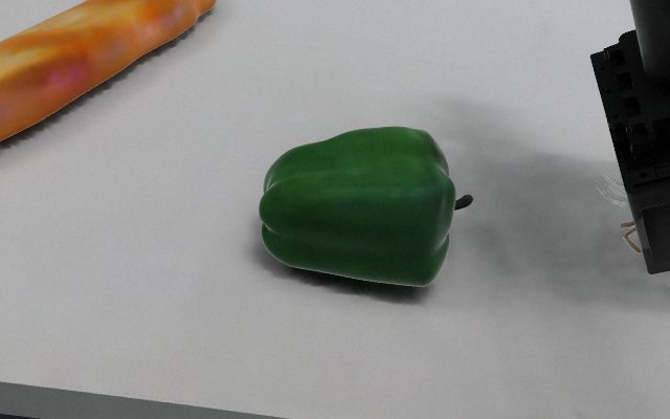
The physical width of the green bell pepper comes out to 3.6 inches.
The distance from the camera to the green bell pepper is 13.0 inches.
